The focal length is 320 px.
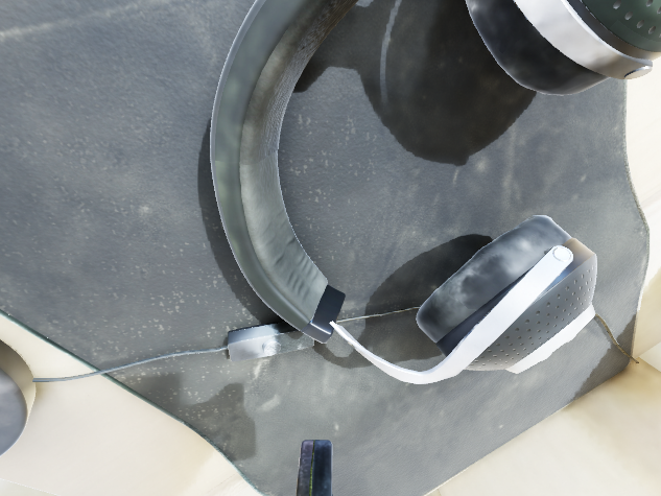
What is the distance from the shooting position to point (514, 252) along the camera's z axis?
16.2cm

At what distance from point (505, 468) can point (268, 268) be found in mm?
421

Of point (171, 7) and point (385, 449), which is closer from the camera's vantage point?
point (171, 7)

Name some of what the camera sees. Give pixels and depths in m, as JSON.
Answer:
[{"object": "black headphones", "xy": [505, 282], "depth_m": 0.159}]

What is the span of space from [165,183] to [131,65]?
0.054 m

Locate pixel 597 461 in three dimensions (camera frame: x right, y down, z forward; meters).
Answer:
(0.296, 0.236, 0.353)

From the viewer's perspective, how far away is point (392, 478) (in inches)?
13.70

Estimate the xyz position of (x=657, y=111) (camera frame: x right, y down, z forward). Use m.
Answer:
(0.249, -0.104, 0.243)

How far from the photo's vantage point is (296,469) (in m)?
0.279

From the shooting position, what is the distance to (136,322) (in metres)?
0.198

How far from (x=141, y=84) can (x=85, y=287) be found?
0.116 m

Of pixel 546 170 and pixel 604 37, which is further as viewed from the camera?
pixel 546 170

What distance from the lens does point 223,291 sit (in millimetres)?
205

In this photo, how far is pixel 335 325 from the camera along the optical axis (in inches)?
7.04

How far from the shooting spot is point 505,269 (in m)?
0.160

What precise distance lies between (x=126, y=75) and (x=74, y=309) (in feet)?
0.436

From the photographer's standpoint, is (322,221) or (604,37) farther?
(322,221)

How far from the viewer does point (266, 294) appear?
0.168 metres
